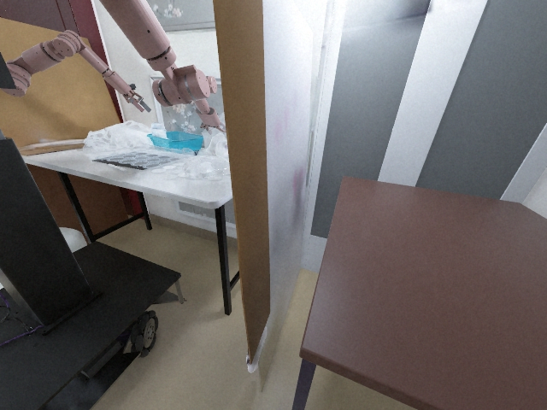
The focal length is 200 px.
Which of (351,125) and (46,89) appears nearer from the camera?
(351,125)

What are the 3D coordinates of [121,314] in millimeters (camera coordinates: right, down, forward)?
(-532, 385, 702)

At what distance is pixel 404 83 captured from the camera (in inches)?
31.42

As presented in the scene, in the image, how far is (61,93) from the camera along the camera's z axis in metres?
1.136

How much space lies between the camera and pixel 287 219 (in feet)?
2.588

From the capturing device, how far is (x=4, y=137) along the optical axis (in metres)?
0.497

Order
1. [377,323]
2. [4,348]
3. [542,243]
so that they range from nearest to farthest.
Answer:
1. [377,323]
2. [542,243]
3. [4,348]

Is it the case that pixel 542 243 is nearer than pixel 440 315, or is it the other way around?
pixel 440 315

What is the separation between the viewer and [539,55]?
0.651 meters

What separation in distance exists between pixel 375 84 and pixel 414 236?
65.5 centimetres

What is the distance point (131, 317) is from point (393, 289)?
0.821 metres

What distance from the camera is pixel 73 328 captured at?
654 millimetres

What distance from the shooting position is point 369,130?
90.7cm

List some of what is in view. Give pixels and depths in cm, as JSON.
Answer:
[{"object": "clear plastic ring sheet", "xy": [156, 151], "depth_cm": 109.9}, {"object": "upright panel", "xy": [274, 113], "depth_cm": 51.1}]

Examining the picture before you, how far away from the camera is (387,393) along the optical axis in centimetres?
24.8

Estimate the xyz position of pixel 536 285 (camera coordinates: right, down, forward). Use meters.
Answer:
(0.527, 0.162, 0.402)

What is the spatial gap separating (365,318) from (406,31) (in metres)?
0.982

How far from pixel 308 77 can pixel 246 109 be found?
2.033ft
